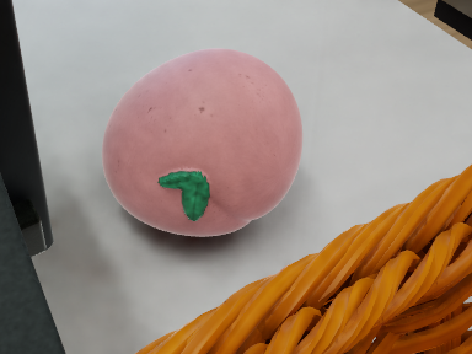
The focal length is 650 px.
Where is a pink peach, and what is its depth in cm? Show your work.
Position in the image: (213, 121)
Opposite edges: (110, 191), (294, 99)
Size in the image = sqrt((294 - 110)^2 + (191 - 99)^2) = 206 px
Physical size: about 6.5 cm
Distance = focal length * physical size / size in the image = 650 * 6.5 / 206 = 20.5 cm
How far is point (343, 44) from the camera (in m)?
0.30
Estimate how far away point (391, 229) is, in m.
0.11
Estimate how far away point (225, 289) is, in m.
0.21
